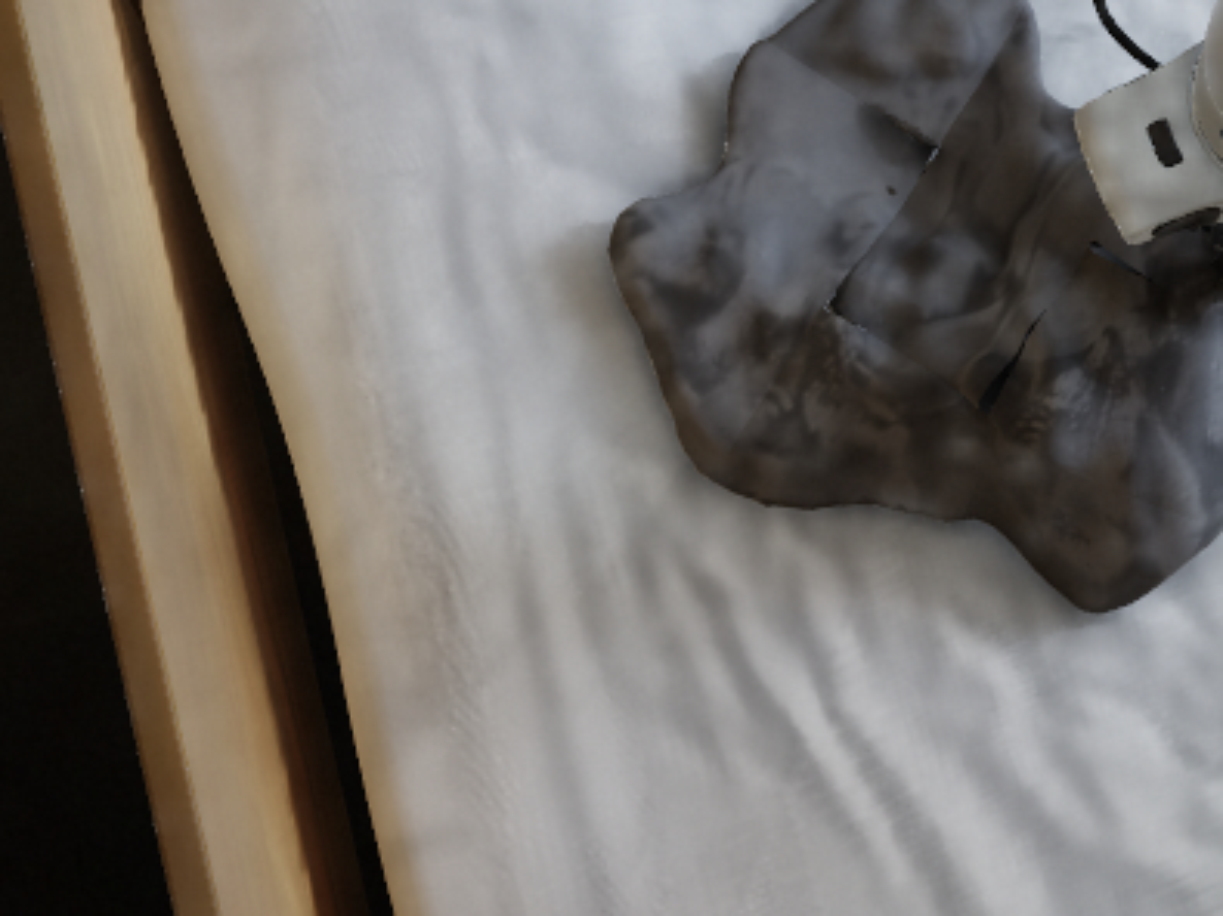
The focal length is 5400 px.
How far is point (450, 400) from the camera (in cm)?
257.9
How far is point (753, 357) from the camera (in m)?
2.553
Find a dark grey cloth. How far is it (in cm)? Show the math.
Pixel: (1020, 323)
Opposite edges: (730, 87), (1173, 575)
Size in the image = √((1173 − 730)² + (575 − 87)²) = 659 px
True size ≈ 31.7 cm
Distance = focal length × true size / size in the image = 5400 × 31.7 / 659 = 259.8 cm
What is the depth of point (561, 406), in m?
2.578
